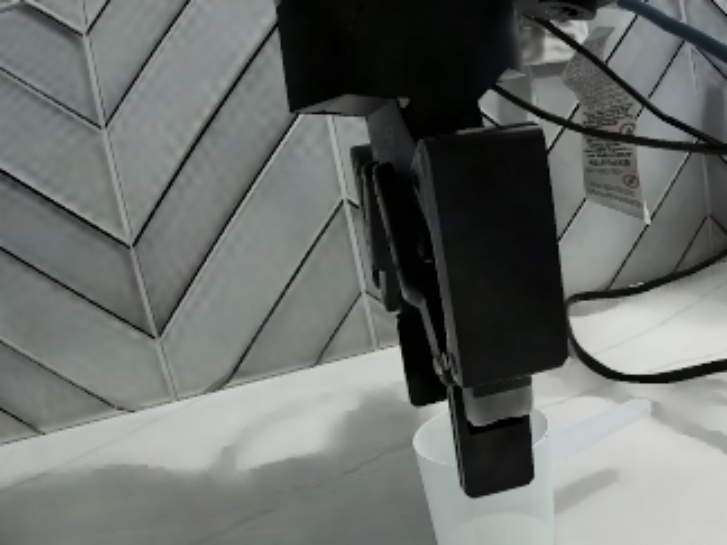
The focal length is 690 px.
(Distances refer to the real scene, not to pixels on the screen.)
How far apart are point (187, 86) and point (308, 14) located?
0.902 feet

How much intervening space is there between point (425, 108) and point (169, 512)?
0.235 meters

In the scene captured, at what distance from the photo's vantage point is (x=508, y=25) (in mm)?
185

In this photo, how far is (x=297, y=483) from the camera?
0.317 m

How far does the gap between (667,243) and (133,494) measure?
43.6 centimetres

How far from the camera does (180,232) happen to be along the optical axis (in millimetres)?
449

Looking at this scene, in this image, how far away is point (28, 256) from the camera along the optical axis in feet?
1.415

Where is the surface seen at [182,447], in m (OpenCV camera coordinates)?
(-0.107, 0.101, 0.385)

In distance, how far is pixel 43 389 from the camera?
1.467 ft

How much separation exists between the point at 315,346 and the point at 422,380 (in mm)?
223

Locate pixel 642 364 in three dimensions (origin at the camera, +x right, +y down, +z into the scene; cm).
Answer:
(16.0, 5.1, 36.8)

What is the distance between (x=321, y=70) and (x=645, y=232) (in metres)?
0.404

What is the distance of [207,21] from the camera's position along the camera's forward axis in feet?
1.409

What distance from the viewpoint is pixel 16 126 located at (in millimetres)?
416

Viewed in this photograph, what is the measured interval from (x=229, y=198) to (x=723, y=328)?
0.333m

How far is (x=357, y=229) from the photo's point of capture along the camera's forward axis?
472 millimetres

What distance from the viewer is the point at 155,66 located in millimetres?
428

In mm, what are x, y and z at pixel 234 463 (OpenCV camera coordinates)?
(-69, 101, 352)
